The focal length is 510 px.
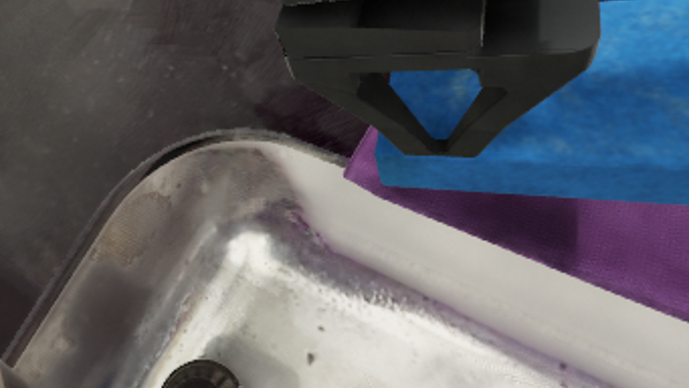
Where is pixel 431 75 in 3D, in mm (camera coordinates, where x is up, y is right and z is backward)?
(44, 29, -198)

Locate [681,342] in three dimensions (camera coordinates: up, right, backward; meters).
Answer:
(-0.079, 0.172, -0.323)

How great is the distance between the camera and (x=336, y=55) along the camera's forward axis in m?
0.123

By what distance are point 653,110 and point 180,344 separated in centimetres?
40.4

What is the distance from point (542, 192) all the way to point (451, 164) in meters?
0.030

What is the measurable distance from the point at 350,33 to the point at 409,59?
1.5 centimetres

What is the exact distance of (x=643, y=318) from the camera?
0.318m

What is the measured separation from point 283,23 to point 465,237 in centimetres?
23.9

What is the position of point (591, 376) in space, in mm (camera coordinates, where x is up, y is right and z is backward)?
(-128, 164, -410)

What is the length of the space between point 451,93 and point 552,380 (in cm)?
30.3

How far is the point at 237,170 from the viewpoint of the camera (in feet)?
1.268

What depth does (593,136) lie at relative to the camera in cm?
17.3

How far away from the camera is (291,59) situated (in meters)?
0.126

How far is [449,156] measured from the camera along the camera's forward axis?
0.178m

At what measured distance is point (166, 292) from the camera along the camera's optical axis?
0.436m

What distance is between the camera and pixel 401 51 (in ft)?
0.392

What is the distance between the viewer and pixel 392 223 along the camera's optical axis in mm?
373
